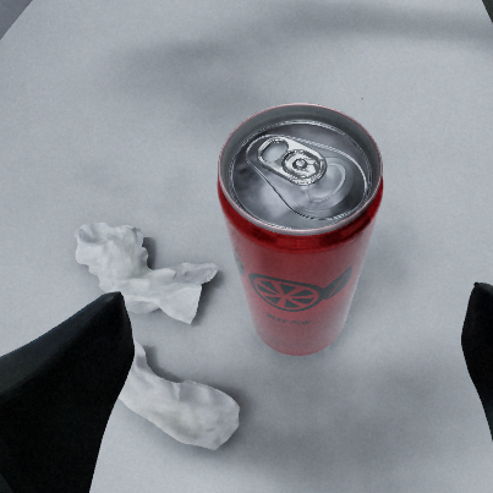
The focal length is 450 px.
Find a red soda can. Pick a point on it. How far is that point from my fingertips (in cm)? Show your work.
Where the fingertips would meet: at (298, 318), depth ≈ 12.6 cm
Red soda can: at (291, 220), depth ≈ 13.6 cm
Ahead = object depth − fingertip depth = 13.6 − 12.6 = 1.0 cm
Right of the fingertips ≈ -0.1 cm
Down from the fingertips ≈ -2.8 cm
Total distance = √(ahead² + right² + down²) = √(1.0² + (-0.1)² + (-2.8)²) = 3.0 cm
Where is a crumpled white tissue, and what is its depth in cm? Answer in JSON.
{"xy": [143, 388], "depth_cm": 22.0}
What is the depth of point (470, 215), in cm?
29.4
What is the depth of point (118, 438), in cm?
23.0
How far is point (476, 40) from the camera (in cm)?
40.3
